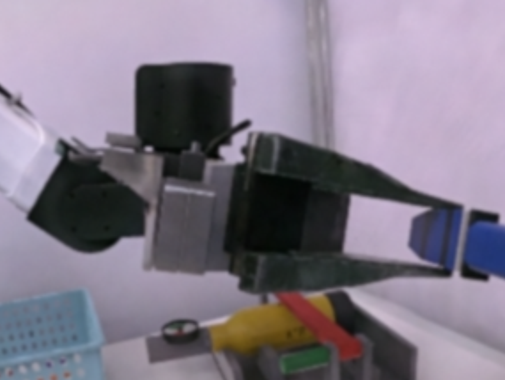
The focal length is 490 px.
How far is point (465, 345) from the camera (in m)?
0.623
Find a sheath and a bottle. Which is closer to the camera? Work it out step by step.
Sheath: at (440, 242), depth ≈ 27.0 cm
Bottle: at (254, 320), depth ≈ 57.0 cm
Depths: 27.0 < 57.0
Answer: sheath
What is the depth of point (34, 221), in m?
0.291
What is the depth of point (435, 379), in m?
0.547
